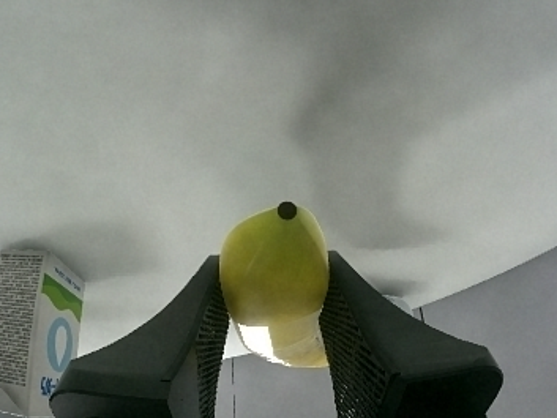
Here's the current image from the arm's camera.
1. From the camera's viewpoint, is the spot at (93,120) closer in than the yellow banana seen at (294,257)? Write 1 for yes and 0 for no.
0
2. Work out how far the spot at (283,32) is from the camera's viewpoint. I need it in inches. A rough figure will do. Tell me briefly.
4 inches or so.
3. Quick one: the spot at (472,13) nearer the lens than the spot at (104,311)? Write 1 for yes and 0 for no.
1
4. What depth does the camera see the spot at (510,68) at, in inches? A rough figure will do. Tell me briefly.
Maybe 4 inches.
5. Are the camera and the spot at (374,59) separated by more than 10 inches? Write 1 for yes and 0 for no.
0
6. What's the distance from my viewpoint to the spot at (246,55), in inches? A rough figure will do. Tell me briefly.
It's about 4 inches away.
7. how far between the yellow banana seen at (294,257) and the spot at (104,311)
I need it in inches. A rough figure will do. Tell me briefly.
12 inches
